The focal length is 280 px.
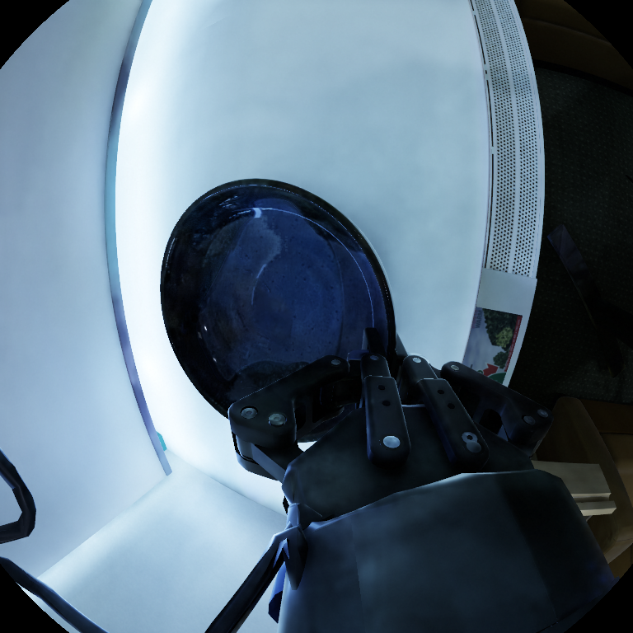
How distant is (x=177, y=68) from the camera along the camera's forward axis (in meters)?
0.211

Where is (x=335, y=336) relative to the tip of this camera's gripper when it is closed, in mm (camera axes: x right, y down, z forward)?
(-25, -1, 38)

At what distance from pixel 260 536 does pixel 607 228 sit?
1280mm

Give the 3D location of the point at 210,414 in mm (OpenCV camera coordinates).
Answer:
(-145, 135, 344)

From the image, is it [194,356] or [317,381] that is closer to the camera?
[317,381]

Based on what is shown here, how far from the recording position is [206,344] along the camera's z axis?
0.235 m

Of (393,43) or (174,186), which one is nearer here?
(393,43)

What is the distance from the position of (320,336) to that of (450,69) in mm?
233

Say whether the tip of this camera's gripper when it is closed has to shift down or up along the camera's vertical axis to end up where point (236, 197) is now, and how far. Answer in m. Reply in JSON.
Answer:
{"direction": "up", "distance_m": 0.094}

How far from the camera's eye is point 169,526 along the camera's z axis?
305mm

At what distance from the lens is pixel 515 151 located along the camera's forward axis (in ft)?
0.780

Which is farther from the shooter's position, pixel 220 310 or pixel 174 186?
pixel 174 186

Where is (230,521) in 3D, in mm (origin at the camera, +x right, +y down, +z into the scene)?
(-136, 323, 338)

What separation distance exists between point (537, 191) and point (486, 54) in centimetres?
20.6

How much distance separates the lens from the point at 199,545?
286 millimetres

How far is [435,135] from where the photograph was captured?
0.150m

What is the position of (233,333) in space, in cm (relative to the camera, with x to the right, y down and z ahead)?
(-7.4, 1.5, 23.9)

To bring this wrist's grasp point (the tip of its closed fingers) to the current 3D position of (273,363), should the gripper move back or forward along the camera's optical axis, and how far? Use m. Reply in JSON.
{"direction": "forward", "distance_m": 0.064}

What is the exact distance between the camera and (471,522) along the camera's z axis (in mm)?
29

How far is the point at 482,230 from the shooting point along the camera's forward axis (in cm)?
15.7

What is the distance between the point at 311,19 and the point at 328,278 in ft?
0.806

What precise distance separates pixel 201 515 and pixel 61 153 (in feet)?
1.753

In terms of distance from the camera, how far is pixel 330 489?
6.1 centimetres

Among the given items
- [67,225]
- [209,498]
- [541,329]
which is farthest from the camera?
[541,329]

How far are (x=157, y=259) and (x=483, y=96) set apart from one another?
370mm

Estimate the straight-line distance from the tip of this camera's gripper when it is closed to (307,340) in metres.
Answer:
0.071

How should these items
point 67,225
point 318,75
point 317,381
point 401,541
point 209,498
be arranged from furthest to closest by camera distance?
point 209,498
point 67,225
point 318,75
point 317,381
point 401,541
